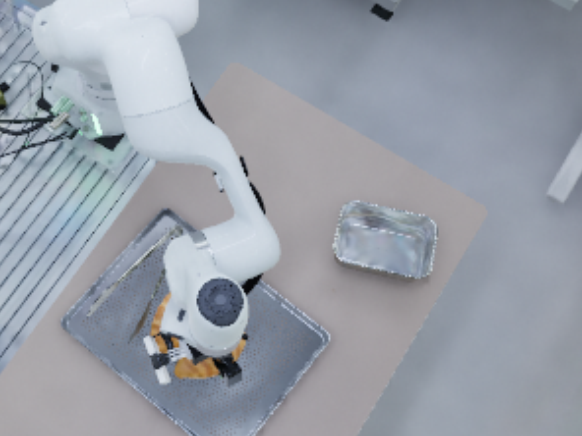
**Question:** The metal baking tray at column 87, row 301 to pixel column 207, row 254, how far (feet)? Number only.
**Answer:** 1.4

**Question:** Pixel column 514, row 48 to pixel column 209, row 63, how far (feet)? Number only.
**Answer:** 3.3

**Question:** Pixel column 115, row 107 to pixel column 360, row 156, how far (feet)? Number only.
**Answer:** 1.7

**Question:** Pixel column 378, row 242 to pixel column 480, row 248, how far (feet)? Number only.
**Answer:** 3.4

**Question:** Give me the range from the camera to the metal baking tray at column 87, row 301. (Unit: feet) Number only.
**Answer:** 5.4

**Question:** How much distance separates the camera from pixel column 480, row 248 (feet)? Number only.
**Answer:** 8.9

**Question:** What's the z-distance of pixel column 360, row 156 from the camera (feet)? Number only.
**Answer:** 6.0

